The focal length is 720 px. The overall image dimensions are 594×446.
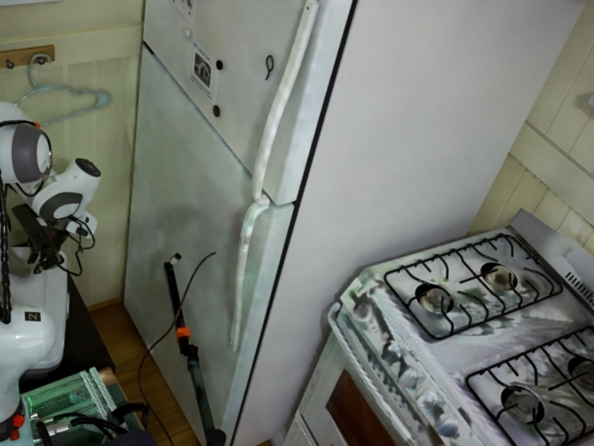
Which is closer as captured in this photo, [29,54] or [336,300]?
[29,54]

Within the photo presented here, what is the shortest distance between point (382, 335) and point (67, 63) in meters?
1.09

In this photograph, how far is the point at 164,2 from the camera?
1778 mm

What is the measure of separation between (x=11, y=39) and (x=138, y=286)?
1.00 m

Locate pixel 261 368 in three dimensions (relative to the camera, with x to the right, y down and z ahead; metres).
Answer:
(-0.103, 0.415, 2.052)

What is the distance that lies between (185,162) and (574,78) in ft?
3.33

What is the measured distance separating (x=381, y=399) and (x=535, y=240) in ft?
2.19

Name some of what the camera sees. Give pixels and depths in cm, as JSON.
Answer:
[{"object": "stove", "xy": [567, 335], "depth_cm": 183.4}, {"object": "light blue clothes hanger", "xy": [105, 101], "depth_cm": 208.2}]

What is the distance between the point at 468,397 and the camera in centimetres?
163.0

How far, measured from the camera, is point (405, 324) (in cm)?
175.5

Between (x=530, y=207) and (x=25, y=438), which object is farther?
(x=530, y=207)

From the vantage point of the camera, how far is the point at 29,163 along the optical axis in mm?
1227

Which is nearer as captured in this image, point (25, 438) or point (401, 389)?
point (25, 438)

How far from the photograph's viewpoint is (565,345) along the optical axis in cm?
184.8

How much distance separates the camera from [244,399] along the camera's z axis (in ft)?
7.05

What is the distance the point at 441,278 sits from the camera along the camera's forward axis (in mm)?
1933

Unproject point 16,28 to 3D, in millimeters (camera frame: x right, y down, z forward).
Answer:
(-705, -489, 1790)

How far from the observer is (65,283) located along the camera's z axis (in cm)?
202.8
